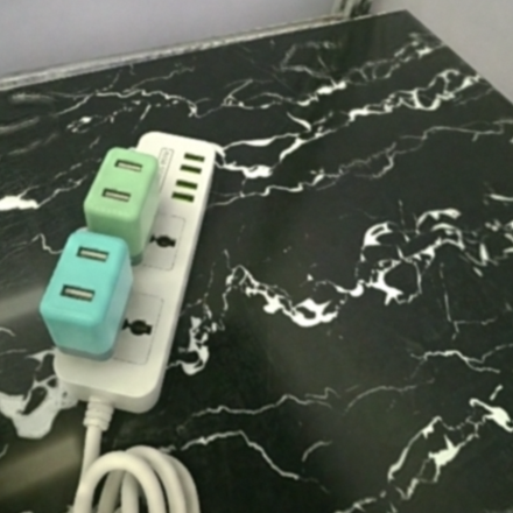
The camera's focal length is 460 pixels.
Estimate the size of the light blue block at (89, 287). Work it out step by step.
True span ~ 5.6 cm
Edge pixels: (69, 355), (106, 235)
Span in the image = sqrt((106 - 69)**2 + (355 - 235)**2) = 126 px
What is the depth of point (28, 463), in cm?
21.2
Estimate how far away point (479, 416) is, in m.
0.241
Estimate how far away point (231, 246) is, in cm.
28.8
